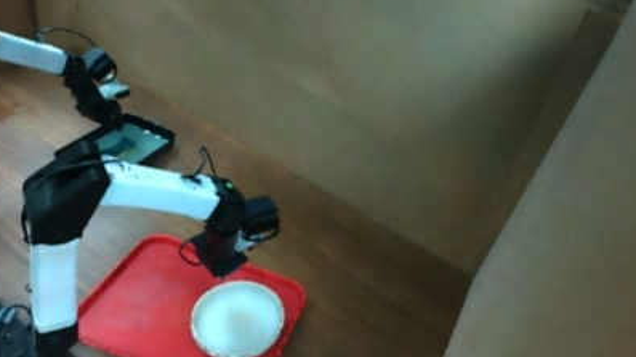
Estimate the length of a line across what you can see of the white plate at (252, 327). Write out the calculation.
Real size ≈ 18.3 cm
Opposite edges: (192, 319), (283, 319)
Size in the image = 283 - 192 = 91 px
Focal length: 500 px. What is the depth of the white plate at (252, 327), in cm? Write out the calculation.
Depth = focal length × real size / size in the image = 500 × 18.3 / 91 = 100.5 cm
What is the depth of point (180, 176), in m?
0.791
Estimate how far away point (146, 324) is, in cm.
101.7
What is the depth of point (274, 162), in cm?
152.2
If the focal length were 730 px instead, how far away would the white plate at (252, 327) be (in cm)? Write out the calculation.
Depth = focal length × real size / size in the image = 730 × 18.3 / 91 = 146.8 cm
